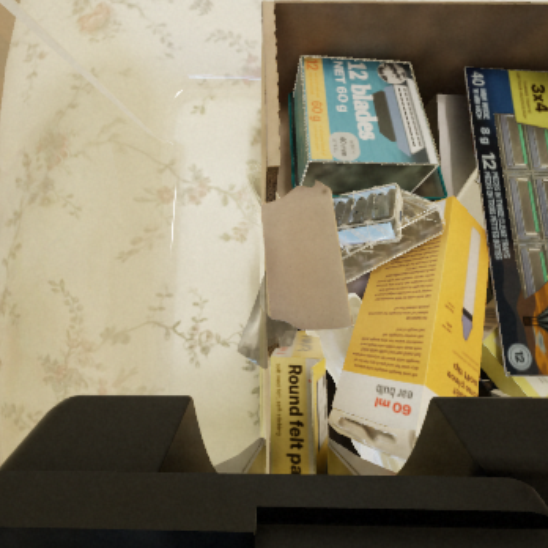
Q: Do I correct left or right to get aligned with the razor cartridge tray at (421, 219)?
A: right
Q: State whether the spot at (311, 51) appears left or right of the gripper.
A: right
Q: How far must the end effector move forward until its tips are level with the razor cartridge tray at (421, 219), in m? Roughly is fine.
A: 0.06
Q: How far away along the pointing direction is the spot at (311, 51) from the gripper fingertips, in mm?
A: 128
